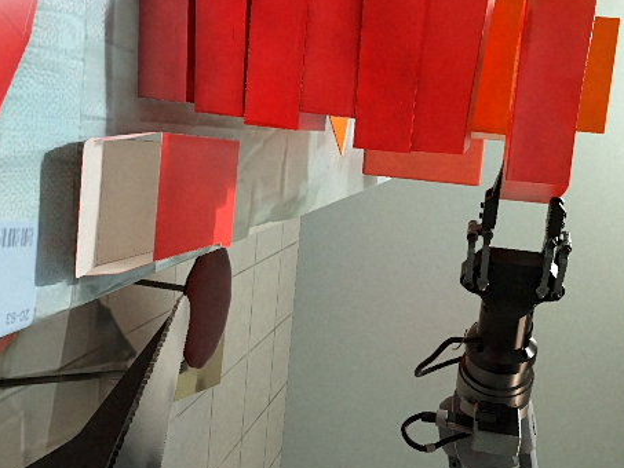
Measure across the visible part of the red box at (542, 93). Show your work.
Physical span ≈ 5.5 cm
Endpoints: (511, 88), (579, 99)
Span in pixels = √((579 − 511)² + (99 − 88)²) = 69 px
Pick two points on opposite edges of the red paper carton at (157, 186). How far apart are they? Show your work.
Physical span ≈ 10.5 cm
Endpoints: (152, 262), (162, 132)
Span in pixels = √((162 − 152)² + (262 − 132)²) = 130 px
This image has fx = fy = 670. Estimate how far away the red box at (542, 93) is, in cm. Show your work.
Depth = focal length × physical span ÷ span in pixels = 670 × 5.5 ÷ 69 = 53.4 cm
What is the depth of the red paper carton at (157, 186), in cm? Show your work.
Depth = focal length × physical span ÷ span in pixels = 670 × 10.5 ÷ 130 = 54.1 cm
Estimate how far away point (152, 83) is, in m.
0.54
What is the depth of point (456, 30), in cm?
50.1
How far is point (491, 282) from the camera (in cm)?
59.4
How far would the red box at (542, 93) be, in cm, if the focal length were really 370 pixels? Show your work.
Depth = focal length × physical span ÷ span in pixels = 370 × 5.5 ÷ 69 = 29.5 cm
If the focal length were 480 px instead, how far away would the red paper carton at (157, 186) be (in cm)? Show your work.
Depth = focal length × physical span ÷ span in pixels = 480 × 10.5 ÷ 130 = 38.8 cm
